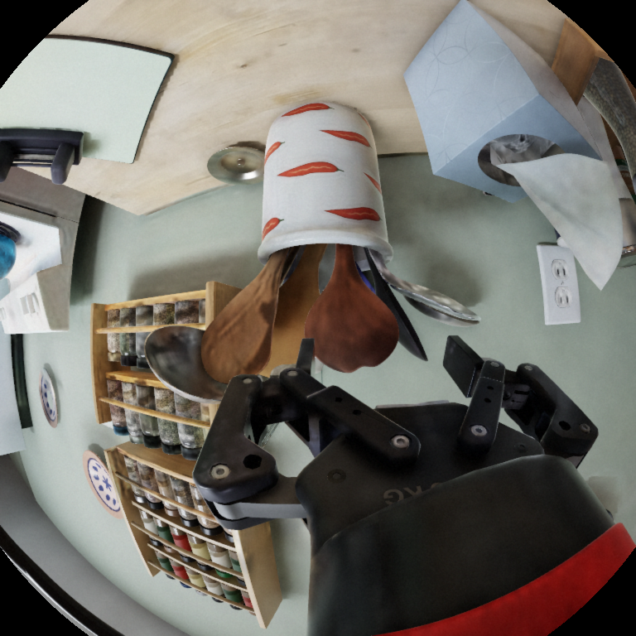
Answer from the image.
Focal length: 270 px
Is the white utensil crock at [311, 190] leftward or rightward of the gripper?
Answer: Left
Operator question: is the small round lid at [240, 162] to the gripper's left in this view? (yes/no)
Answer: Yes
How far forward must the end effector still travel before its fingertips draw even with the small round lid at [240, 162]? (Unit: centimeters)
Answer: 22.9 centimeters
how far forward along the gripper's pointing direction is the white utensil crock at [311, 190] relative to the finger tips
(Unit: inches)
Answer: 3.7 inches
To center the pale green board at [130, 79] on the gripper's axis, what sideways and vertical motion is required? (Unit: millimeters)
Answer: 222 millimeters to the left, then 243 millimeters up
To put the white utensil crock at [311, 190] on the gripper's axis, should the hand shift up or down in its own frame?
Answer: Up
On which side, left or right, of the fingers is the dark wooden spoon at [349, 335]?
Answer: Left
